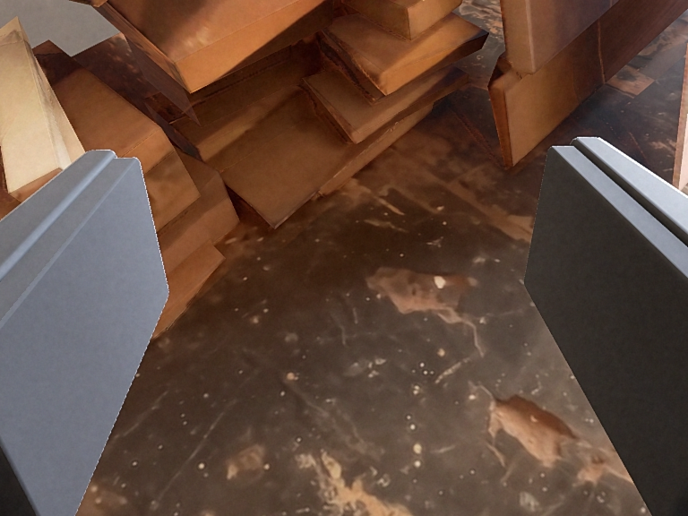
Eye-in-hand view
- Let me check the distance from the spot at pixel (x=122, y=155) to the pale wooden board @ (x=75, y=146).
- 2.0 inches.
- does the pale wooden board @ (x=75, y=146) sit further than 39 inches away from the lens
Return a boolean.
- False
- the depth at the spot at pixel (x=126, y=358)?
- 2.6 inches.
- which of the spot at pixel (x=58, y=303) and the spot at pixel (x=556, y=149) does the camera see from farther away
- The spot at pixel (x=556, y=149).
- So how far is the spot at pixel (x=58, y=303) from the spot at pixel (x=556, y=149)?
- 2.4 inches.
